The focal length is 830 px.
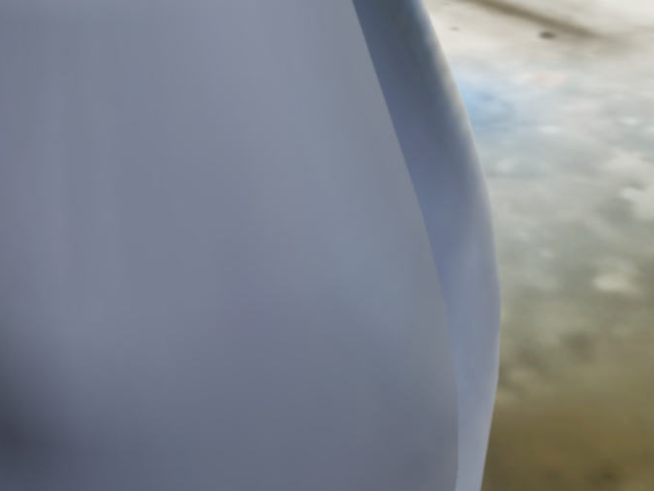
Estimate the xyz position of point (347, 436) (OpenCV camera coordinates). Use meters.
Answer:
(0.002, 0.015, 0.064)

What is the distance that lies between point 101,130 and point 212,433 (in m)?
0.023

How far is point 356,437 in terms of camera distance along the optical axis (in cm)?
6.4

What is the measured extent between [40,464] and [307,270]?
0.025 metres

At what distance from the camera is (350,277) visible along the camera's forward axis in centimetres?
6.0

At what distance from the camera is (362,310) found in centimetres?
6.1

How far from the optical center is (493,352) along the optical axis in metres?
0.079

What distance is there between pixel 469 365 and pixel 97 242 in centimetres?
3.5

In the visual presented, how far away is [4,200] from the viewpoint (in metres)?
0.055

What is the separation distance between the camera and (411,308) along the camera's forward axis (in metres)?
0.064

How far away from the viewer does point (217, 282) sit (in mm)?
56

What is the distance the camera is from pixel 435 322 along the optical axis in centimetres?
6.6

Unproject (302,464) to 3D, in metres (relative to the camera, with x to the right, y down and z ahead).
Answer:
(-0.002, 0.017, 0.063)

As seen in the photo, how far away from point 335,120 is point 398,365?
0.020m

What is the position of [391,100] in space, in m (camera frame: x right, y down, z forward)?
(0.005, -0.011, 0.061)

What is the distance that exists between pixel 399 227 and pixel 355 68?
0.012 meters

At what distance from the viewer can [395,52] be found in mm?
61

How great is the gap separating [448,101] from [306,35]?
0.060 feet
